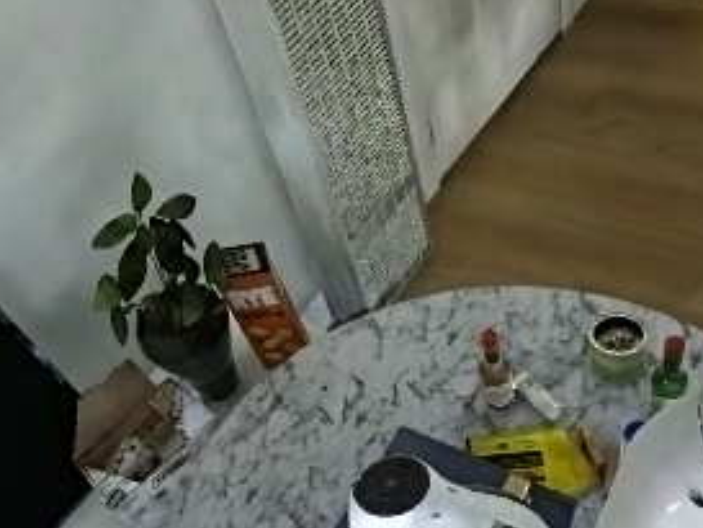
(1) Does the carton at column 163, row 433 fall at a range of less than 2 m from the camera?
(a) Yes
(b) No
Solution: (a)
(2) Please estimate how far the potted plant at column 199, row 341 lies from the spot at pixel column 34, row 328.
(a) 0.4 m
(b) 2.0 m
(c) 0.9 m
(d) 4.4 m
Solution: (a)
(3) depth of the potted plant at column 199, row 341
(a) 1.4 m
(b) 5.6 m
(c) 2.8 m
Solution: (a)
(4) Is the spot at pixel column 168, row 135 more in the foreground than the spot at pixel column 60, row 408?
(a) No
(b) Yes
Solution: (a)
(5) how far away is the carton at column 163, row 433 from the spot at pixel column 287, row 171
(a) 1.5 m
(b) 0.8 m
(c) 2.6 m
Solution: (b)
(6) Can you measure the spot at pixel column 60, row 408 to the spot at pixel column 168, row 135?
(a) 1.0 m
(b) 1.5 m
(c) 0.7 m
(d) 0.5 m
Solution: (c)
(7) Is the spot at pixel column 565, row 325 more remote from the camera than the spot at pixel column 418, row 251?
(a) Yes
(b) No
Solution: (b)
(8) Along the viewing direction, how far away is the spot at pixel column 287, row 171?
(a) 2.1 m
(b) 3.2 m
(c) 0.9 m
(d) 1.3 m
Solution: (a)
